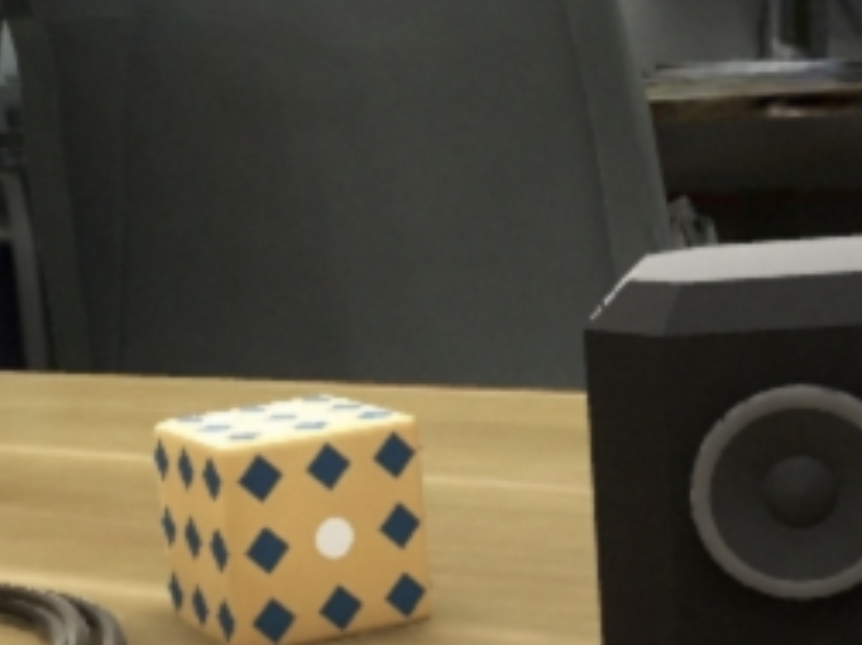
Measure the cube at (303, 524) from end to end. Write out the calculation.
Physical size: about 7.3 cm
Edges: (165, 539), (425, 511)
Apparent size = sqrt((425 - 165)^2 + (539 - 511)^2) = 262 px
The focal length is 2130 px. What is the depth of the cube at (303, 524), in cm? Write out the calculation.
Depth = focal length * physical size / apparent size = 2130 * 7.3 / 262 = 59.3 cm
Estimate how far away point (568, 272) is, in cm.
142.5
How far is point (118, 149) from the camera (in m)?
1.472
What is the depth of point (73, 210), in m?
1.517
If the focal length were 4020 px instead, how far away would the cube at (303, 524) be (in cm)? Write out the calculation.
Depth = focal length * physical size / apparent size = 4020 * 7.3 / 262 = 112.0 cm
